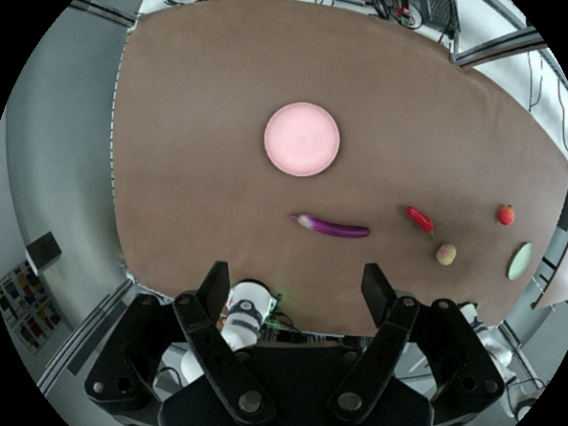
Estimate the distance between the camera and the light green dish at pixel <522, 261>. [cm] Roughly is fine. Just the number.
=> 60
What is the depth value of the pink plate at pixel <286, 134> (cm)? Roughly is fine. Just the number.
=> 55
What's the depth of the purple eggplant at pixel <305, 221> in this frame (cm)? Roughly is fine. Just the number.
=> 60
Measure the straight-line distance from the red chili pepper at pixel <423, 219> to the pink plate at pixel <286, 134>. [cm] Roughly is fine. Just the number.
=> 49
Of the surface at <429, 198> and the surface at <300, 15>, is the latter farther from the camera? (Y/N)
=> N
camera to the surface at <327, 229> distance pls
[cm] Roughly is fine. Just the number.
=> 60
